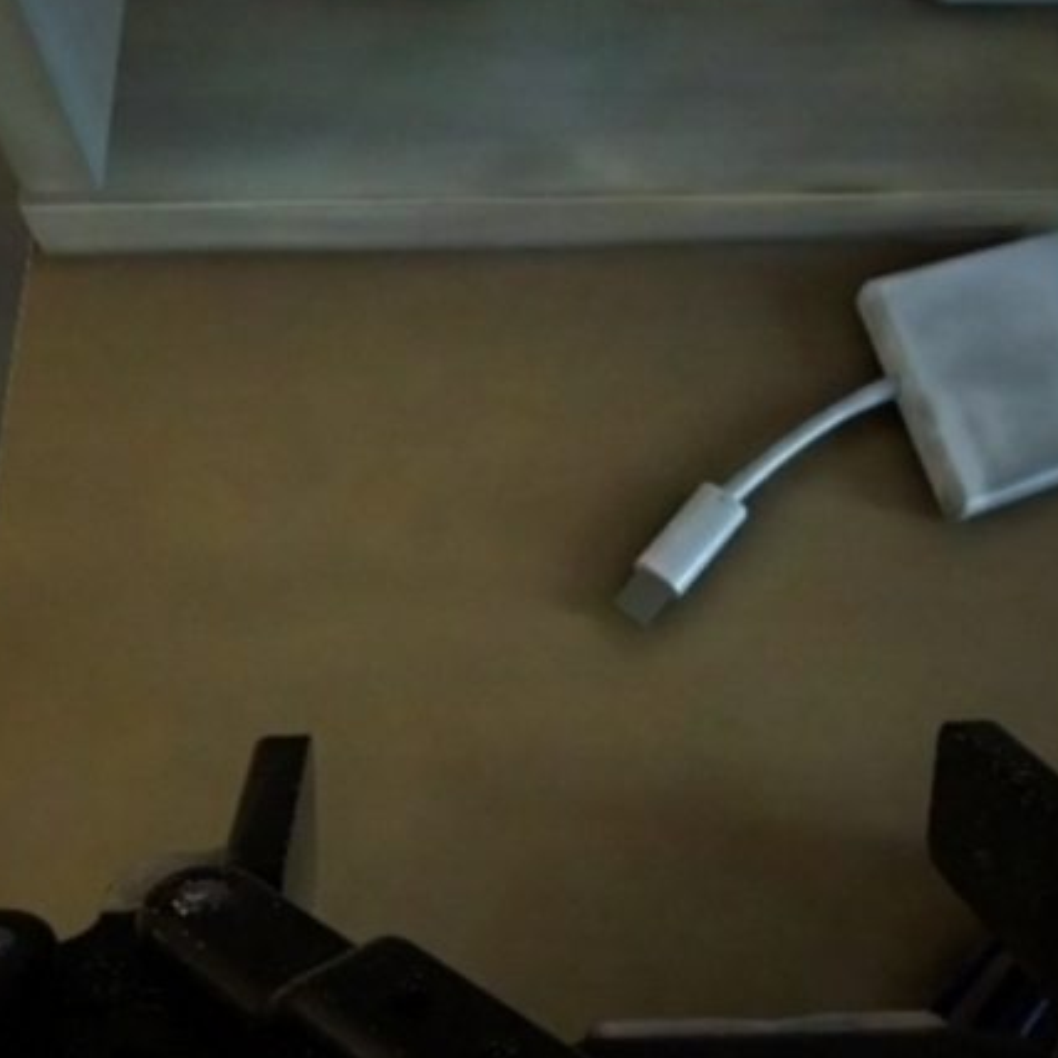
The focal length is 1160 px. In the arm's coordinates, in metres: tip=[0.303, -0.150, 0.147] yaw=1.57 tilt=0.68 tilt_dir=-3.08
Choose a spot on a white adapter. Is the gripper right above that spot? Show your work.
White adapter: pixel (1029, 318)
Spot straight below the gripper: (580, 813)
Gap right in the picture ≈ 0.104 m
Gap up in the picture ≈ 0.101 m
Picture right, in the arm's axes = (cos(yaw), sin(yaw)) = (cos(1.57), sin(1.57)) = (0.001, 1.000)
Picture up, in the arm's axes = (-sin(yaw), cos(yaw)) = (-1.000, 0.001)
Move = gap right × picture right + gap up × picture up = 0.104 × (0.001, 1.000) + 0.101 × (-1.000, 0.001) = (-0.101, 0.104) m
New position = tip + move = (0.303, -0.150) + (-0.101, 0.104) = (0.202, -0.046) m
Length of the move = √((-0.101)² + 0.104²) = 0.145 m
Lined up (within 0.02 m)? 0.145 ≥ 0.02, so no
